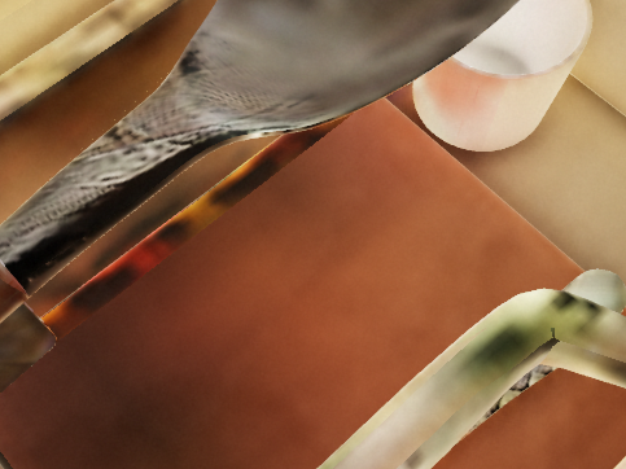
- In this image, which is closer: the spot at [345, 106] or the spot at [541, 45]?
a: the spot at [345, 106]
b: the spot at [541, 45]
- a
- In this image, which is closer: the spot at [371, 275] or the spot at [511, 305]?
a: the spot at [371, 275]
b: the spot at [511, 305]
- b
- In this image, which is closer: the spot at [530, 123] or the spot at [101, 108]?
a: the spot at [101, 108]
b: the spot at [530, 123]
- a
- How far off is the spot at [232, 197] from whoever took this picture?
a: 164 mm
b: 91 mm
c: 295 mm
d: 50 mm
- c
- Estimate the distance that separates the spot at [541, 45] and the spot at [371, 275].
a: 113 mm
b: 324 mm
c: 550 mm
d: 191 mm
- a
